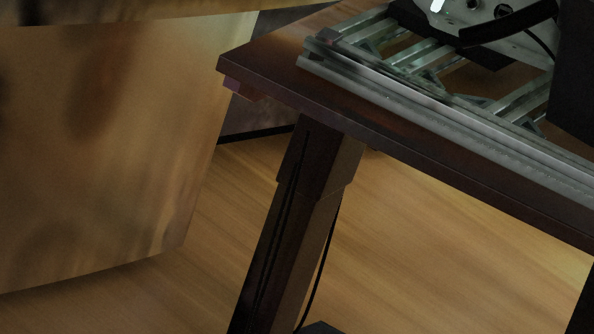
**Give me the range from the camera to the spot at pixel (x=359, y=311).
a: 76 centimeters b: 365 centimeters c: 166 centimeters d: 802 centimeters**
b: 365 centimeters

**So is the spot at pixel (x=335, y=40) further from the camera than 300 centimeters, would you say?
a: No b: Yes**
a: No

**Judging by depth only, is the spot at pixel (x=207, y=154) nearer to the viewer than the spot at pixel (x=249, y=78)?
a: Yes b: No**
b: No

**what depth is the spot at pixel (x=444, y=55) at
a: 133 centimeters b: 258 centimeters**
b: 258 centimeters

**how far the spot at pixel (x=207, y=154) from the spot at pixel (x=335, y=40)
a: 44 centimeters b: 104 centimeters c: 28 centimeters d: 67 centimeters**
b: 104 centimeters

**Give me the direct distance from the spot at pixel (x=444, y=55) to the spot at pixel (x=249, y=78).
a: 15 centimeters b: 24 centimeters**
b: 24 centimeters

